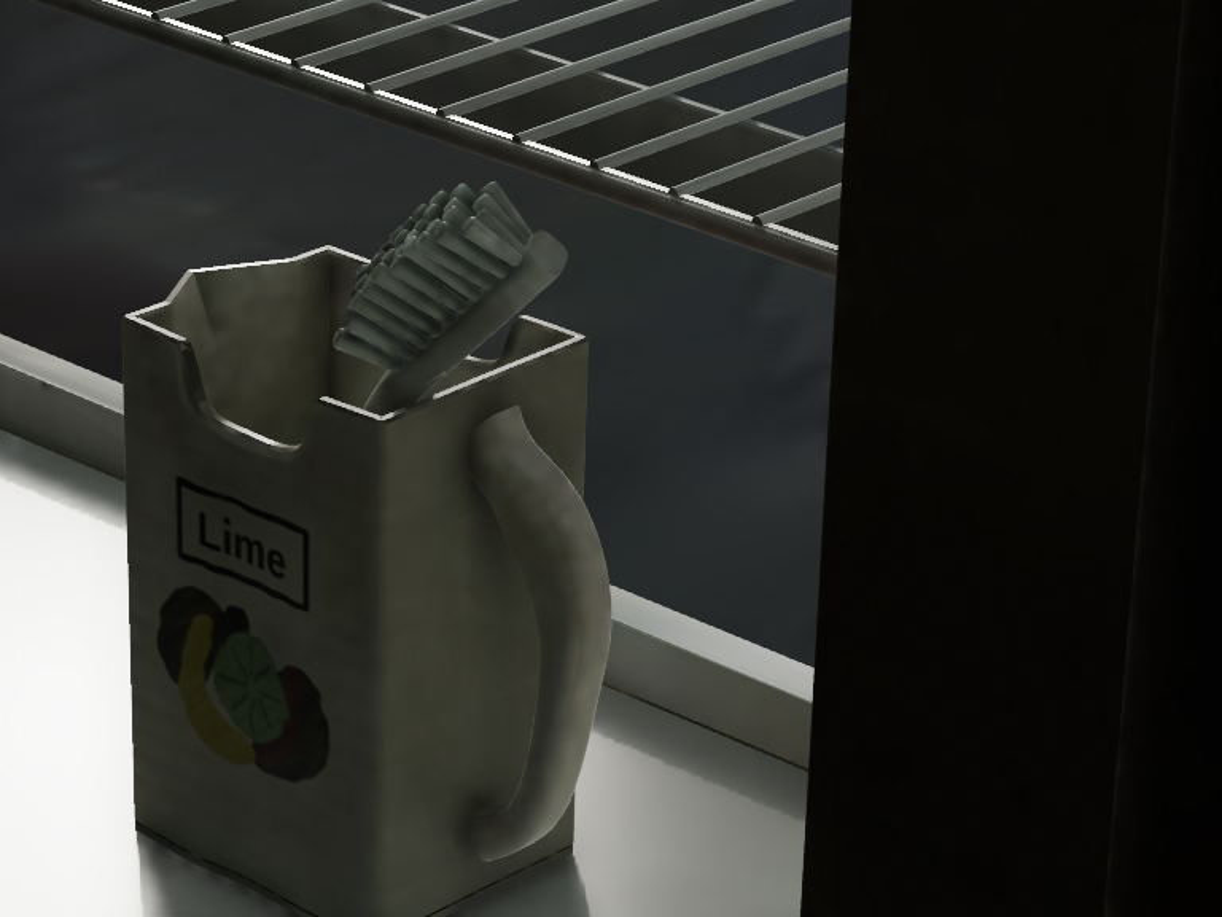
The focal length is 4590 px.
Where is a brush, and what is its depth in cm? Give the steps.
Pixel: (406, 330)
Edge pixels: (387, 242), (478, 345)
Size in pixels = sqrt((478 - 387)^2 + (345 - 242)^2) = 137 px
Real size ≈ 4.1 cm
Depth = focal length * real size / size in pixels = 4590 * 4.1 / 137 = 137.4 cm
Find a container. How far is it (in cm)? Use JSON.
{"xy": [385, 741], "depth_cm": 137.1}
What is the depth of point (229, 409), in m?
1.440
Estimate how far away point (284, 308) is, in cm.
144.4
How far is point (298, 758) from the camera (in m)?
1.394
